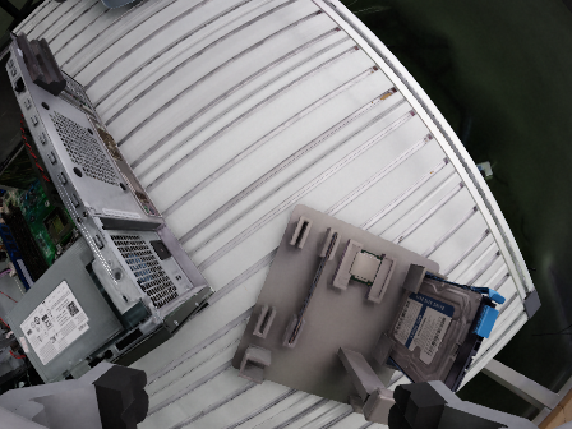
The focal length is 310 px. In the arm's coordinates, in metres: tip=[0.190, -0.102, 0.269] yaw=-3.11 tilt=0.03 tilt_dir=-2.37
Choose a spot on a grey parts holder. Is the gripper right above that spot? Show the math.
Grey parts holder: pixel (351, 350)
Spot straight below the gripper: (269, 278)
Error right in the image ≈ 0.109 m
Error up in the image ≈ -0.088 m
Image right, in the arm's axes = (cos(yaw), sin(yaw)) = (cos(-3.11), sin(-3.11)) = (-1.000, -0.032)
Image up, in the arm's axes = (-sin(yaw), cos(yaw)) = (0.032, -1.000)
Move = error right * image right + error up * image up = 0.109 * (-1.000, -0.032) + (-0.088) * (0.032, -1.000) = (-0.112, 0.085) m
Goal = tip + move = (0.190, -0.102) + (-0.112, 0.085) = (0.078, -0.017) m
Distance to move = sqrt((-0.112)^2 + 0.085^2) = 0.141 m
Lined up (within 0.02 m)? 0.141 >= 0.02, so no
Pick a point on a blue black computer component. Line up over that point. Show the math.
Blue black computer component: pixel (437, 328)
Spot straight below the gripper: (269, 278)
Error right in the image ≈ 0.163 m
Error up in the image ≈ -0.029 m
Image right, in the arm's axes = (cos(yaw), sin(yaw)) = (cos(-3.11), sin(-3.11)) = (-1.000, -0.032)
Image up, in the arm's axes = (-sin(yaw), cos(yaw)) = (0.032, -1.000)
Move = error right * image right + error up * image up = 0.163 * (-1.000, -0.032) + (-0.029) * (0.032, -1.000) = (-0.164, 0.024) m
Goal = tip + move = (0.190, -0.102) + (-0.164, 0.024) = (0.026, -0.078) m
Distance to move = sqrt((-0.164)^2 + 0.024^2) = 0.166 m
Lined up before the move (within 0.02 m)? 0.166 >= 0.02, so no
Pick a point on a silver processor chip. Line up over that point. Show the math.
Silver processor chip: pixel (368, 271)
Spot straight below the gripper: (269, 278)
Error right in the image ≈ 0.116 m
Error up in the image ≈ 0.014 m
Image right, in the arm's axes = (cos(yaw), sin(yaw)) = (cos(-3.11), sin(-3.11)) = (-1.000, -0.032)
Image up, in the arm's axes = (-sin(yaw), cos(yaw)) = (0.032, -1.000)
Move = error right * image right + error up * image up = 0.116 * (-1.000, -0.032) + 0.014 * (0.032, -1.000) = (-0.116, -0.018) m
Goal = tip + move = (0.190, -0.102) + (-0.116, -0.018) = (0.074, -0.120) m
Distance to move = sqrt((-0.116)^2 + (-0.018)^2) = 0.117 m
Lined up before the move (within 0.02 m)? 0.117 >= 0.02, so no
